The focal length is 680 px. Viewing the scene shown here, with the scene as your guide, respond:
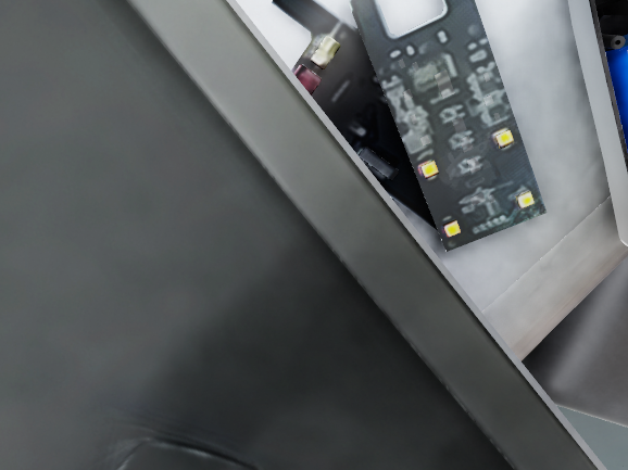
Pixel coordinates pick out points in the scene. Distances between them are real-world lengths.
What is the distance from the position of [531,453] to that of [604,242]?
0.112 meters

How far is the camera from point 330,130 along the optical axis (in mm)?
187

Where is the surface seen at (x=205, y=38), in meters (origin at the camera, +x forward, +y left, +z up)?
(0.179, 0.029, 0.051)

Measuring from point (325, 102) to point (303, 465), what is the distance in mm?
135

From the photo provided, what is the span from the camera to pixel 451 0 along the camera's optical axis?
0.824 feet

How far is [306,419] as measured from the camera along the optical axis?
0.728 ft

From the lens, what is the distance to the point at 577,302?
30.4 cm

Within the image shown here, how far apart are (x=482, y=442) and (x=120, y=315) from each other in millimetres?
124

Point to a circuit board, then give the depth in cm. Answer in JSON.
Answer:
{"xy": [474, 123], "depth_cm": 26.3}

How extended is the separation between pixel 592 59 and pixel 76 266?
0.597 ft

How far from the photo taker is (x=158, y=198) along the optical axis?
0.205 metres

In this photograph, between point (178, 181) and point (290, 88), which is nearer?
point (290, 88)

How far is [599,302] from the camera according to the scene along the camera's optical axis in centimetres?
79.0

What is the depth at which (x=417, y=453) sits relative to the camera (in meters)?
0.223

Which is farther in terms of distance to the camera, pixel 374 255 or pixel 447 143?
pixel 447 143

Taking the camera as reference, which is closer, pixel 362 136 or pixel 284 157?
pixel 284 157

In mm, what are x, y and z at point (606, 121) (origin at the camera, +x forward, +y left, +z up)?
(248, -97, 37)

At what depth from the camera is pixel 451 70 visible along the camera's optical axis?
0.257 metres
